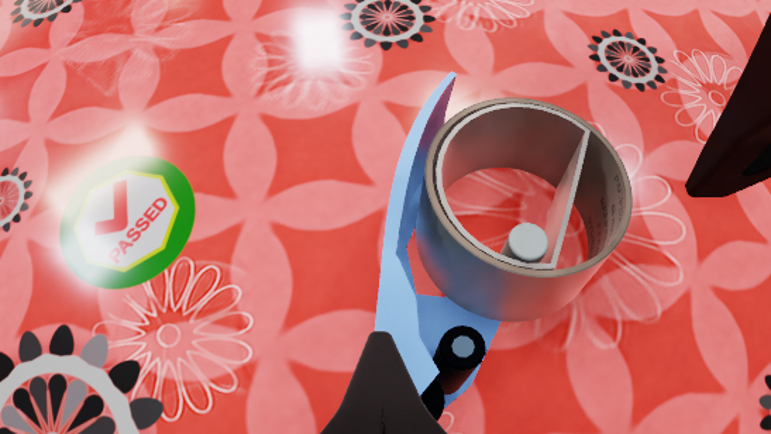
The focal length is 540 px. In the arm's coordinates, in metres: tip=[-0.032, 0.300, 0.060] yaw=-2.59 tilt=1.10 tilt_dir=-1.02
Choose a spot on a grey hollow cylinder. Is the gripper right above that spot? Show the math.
Grey hollow cylinder: pixel (595, 192)
Where the gripper would land: (379, 370)
Error right in the image ≈ 0.096 m
Error up in the image ≈ 0.080 m
Image right, in the arm's axes = (cos(yaw), sin(yaw)) = (cos(-2.59), sin(-2.59)) = (-0.852, -0.524)
Image up, in the arm's axes = (-sin(yaw), cos(yaw)) = (0.524, -0.852)
Move = error right · image right + error up · image up = 0.096 · (-0.852, -0.524) + 0.080 · (0.524, -0.852) = (-0.040, -0.118) m
New position = tip + move = (-0.032, 0.300) + (-0.040, -0.118) = (-0.072, 0.182) m
Distance to move = √((-0.040)² + (-0.118)²) = 0.125 m
Lined up (within 0.02 m)? 0.125 ≥ 0.02, so no
